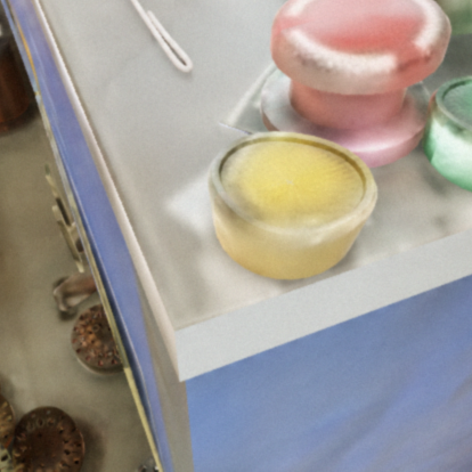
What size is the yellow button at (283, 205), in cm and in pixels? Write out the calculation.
Real span ≈ 3.2 cm
Endpoints: (211, 205), (375, 205)
Apparent span = 375 - 211 = 164 px
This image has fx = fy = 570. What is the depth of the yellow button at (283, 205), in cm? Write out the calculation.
Depth = focal length × real span / apparent span = 570 × 3.2 / 164 = 11.1 cm
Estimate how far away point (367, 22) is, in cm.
12.6
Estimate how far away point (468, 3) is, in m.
0.142
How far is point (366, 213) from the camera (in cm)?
10.8
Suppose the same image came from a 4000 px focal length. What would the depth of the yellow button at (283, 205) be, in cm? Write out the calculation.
Depth = focal length × real span / apparent span = 4000 × 3.2 / 164 = 78.0 cm
